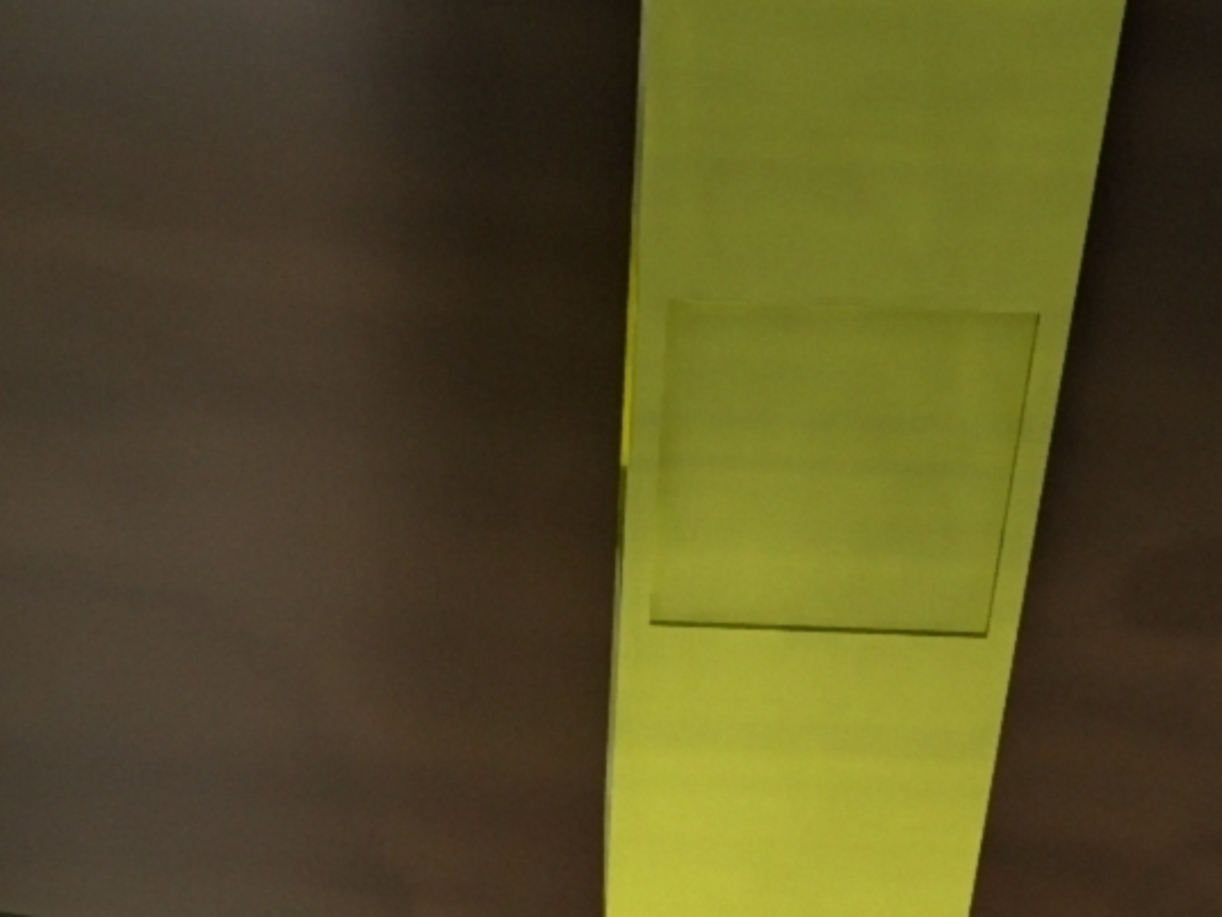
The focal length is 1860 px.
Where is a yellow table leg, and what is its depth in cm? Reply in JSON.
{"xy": [778, 153], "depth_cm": 12.2}
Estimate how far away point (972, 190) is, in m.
0.12
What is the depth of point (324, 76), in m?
0.15
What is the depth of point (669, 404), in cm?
13.1
